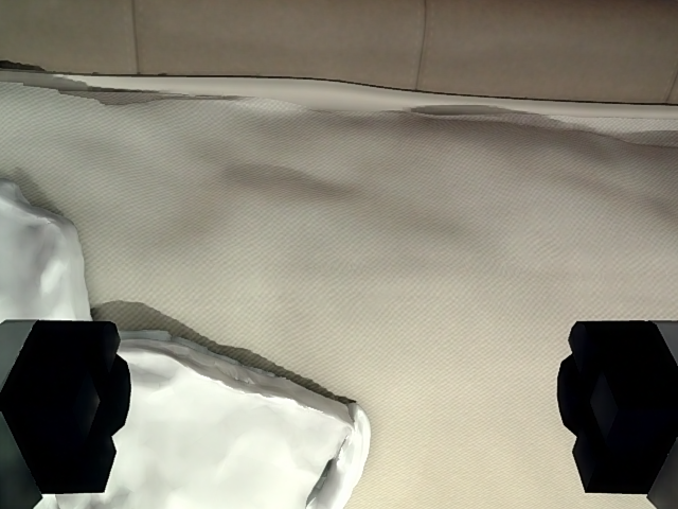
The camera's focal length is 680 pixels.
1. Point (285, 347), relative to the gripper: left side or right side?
left
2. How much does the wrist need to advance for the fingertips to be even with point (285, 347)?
25.3 cm
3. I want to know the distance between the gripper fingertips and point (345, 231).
38.7 cm
